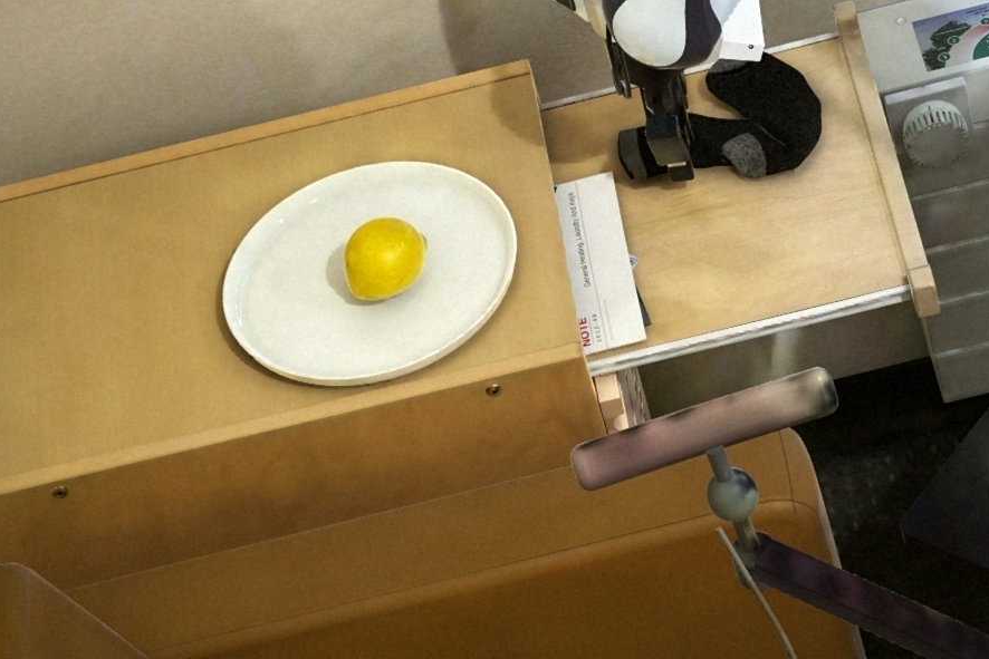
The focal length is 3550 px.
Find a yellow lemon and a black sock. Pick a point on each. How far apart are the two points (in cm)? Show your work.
Yellow lemon: at (370, 272), depth ≈ 304.3 cm
Black sock: at (748, 88), depth ≈ 322.3 cm
Offset in the image plane ≈ 37.4 cm
Depth offset = 322.3 − 304.3 = 18.0 cm
Total distance = √(offset in the image plane² + depth offset²) = √(37.4² + 18.0²) = 41.5 cm
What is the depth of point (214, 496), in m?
3.056
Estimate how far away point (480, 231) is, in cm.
312.2
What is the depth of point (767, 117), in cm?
319.5
